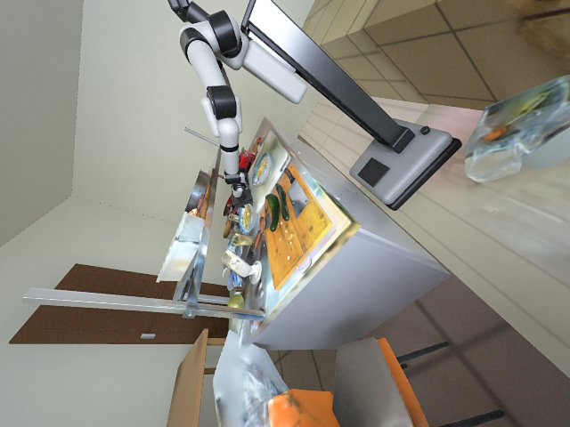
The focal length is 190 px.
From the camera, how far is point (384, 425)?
549mm

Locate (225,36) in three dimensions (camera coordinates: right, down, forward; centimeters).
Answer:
(-19.0, -56.6, 59.9)

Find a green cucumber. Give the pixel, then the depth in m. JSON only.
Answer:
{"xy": [273, 206], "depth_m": 0.853}

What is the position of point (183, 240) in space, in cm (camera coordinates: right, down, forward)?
(-41.0, 11.0, 75.8)

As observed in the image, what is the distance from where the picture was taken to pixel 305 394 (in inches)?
28.60

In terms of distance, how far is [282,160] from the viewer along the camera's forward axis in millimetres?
1038

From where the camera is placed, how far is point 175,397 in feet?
4.956

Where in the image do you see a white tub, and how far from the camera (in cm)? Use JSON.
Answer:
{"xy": [179, 253], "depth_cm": 77.3}

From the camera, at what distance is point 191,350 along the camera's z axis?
1.544 m

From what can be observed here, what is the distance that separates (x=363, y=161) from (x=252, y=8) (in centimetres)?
104.9

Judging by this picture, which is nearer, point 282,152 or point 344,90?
point 344,90

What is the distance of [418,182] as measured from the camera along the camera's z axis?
3.571 ft

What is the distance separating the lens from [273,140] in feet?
4.296

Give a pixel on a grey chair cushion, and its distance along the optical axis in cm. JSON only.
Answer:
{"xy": [363, 360], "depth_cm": 65.4}

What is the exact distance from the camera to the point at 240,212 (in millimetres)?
1203

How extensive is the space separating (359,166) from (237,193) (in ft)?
3.226

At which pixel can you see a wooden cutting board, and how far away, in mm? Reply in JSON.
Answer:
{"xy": [297, 247], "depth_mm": 654}

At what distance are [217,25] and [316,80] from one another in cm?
44.6

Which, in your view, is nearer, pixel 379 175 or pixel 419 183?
pixel 419 183

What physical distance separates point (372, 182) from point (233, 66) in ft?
3.277

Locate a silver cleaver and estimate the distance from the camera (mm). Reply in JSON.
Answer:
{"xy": [297, 197], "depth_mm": 755}

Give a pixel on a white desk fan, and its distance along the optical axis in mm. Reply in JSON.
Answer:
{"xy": [238, 269], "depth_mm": 775}

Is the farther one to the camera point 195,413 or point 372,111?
point 195,413
